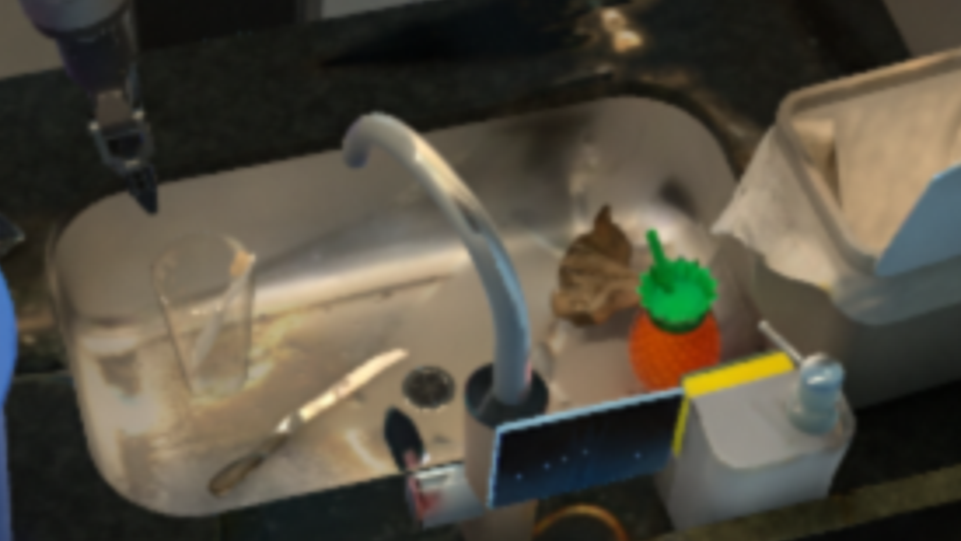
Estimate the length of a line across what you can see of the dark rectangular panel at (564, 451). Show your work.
True size: about 11.8 cm
Edge pixels: (493, 468), (677, 425)
Size in pixels = sqrt((677 - 493)^2 + (468 - 425)^2) = 189 px
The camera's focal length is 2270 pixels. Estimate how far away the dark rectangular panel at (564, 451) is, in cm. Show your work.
Depth = focal length * true size / size in pixels = 2270 * 11.8 / 189 = 141.7 cm
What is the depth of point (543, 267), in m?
1.981
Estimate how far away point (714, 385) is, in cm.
159.9
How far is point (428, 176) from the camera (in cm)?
142.0
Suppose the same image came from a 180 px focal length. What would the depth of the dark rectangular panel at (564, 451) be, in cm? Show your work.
Depth = focal length * true size / size in pixels = 180 * 11.8 / 189 = 11.2 cm
